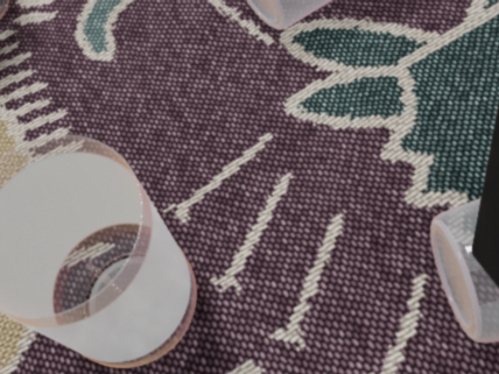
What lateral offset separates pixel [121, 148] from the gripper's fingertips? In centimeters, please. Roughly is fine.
left: 5

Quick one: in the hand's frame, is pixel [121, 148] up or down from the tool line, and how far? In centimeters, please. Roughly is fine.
down: 6

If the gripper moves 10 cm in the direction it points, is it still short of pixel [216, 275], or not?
yes

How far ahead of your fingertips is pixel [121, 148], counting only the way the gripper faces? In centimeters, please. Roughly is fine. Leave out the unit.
19

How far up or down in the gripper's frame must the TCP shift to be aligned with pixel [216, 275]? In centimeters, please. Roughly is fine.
down: 10

